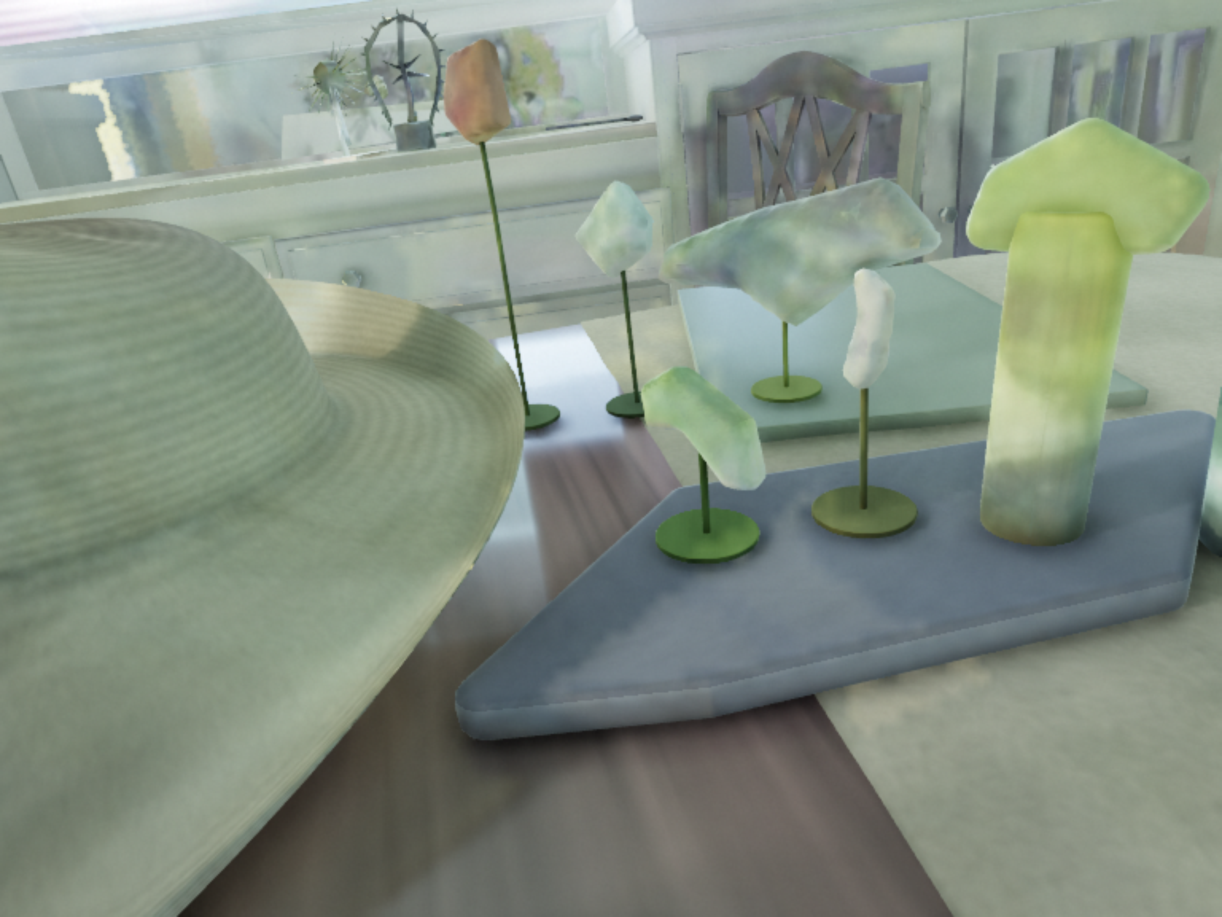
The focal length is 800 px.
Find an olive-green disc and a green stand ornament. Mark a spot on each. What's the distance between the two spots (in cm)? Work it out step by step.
Olive-green disc: pixel (842, 507), depth: about 25.6 cm
Green stand ornament: pixel (735, 534), depth: about 24.9 cm
Difference in the image plane: about 3.6 cm
Depth difference = 25.6 - 24.9 = 0.7 cm
Straight-line distance = sqrt(difference in the image plane^2 + depth difference^2) = sqrt(3.6^2 + 0.7^2) = 3.7 cm
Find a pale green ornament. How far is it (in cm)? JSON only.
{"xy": [613, 214], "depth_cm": 34.8}
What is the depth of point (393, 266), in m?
1.34
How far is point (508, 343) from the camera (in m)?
0.54
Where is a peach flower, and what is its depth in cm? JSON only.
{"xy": [478, 113], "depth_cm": 33.1}
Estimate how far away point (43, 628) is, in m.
0.17
